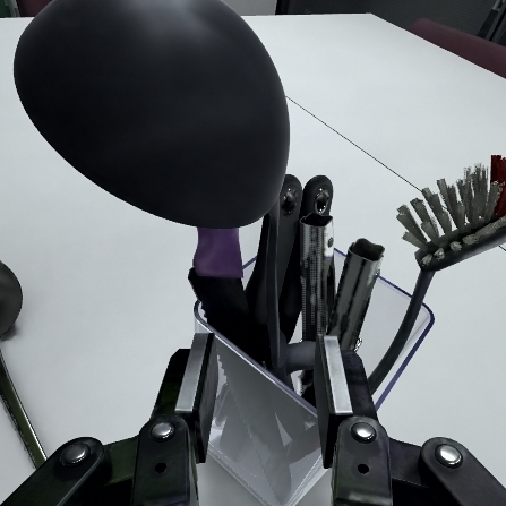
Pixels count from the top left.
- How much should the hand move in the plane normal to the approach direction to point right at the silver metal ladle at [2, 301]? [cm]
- 23.7 cm to the left, 10.0 cm down
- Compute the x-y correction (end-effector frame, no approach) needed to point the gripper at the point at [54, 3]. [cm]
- 5.4 cm to the left, 10.3 cm up
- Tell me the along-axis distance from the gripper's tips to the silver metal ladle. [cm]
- 19.8 cm
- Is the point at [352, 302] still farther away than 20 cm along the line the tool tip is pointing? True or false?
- False
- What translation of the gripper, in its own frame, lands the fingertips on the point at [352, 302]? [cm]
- 4.7 cm to the right, 2.6 cm down, 7.7 cm forward
